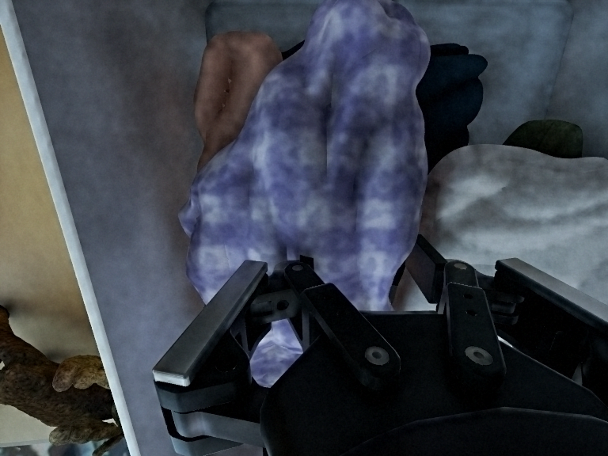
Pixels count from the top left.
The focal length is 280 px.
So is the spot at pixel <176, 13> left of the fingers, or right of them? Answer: Looks like left.
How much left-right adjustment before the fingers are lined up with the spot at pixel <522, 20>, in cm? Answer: It's 12.6cm to the right.
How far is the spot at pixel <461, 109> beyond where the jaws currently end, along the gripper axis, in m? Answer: The spot at pixel <461, 109>: 0.034m.
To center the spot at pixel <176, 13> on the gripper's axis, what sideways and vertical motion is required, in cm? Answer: You'd move 11.0cm to the left and 13.2cm up.
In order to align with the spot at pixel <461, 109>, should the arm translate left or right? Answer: Right, I think.
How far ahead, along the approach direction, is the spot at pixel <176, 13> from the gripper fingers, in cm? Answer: I'd say 4.3cm.
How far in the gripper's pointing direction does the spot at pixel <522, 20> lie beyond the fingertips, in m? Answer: Approx. 0.094m.
